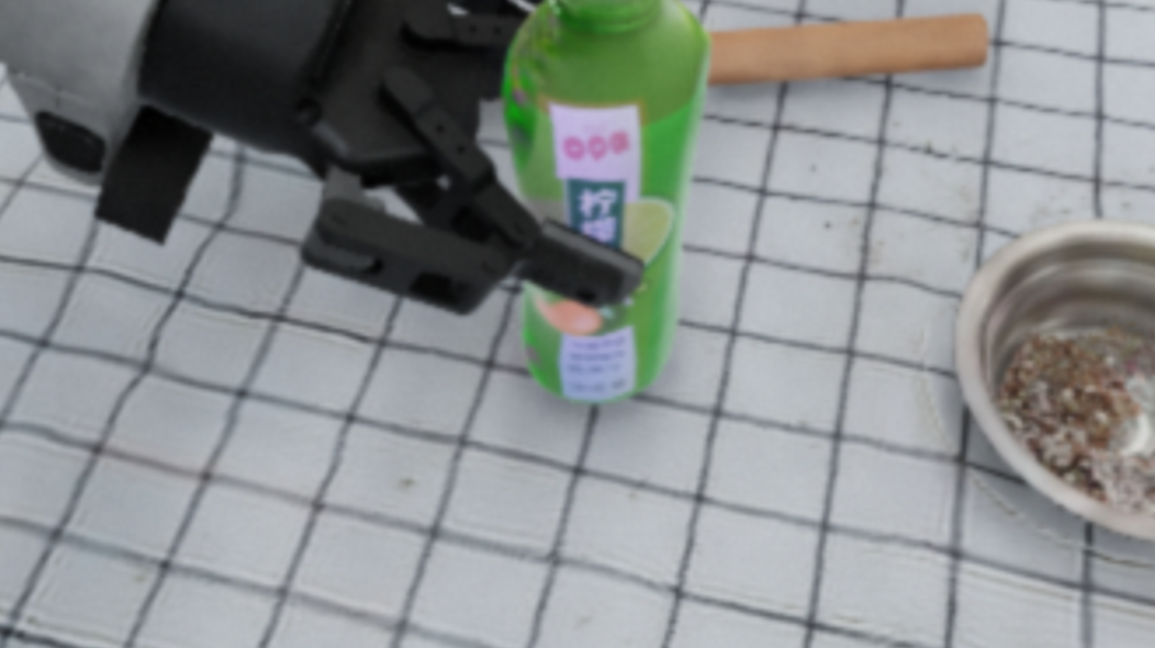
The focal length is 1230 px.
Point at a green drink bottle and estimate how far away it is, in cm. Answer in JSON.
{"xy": [593, 145], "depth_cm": 35.8}
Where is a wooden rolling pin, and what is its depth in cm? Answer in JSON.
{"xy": [782, 64], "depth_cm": 57.2}
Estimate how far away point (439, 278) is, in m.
0.384
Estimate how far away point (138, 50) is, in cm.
35.7
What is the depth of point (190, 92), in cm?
36.6
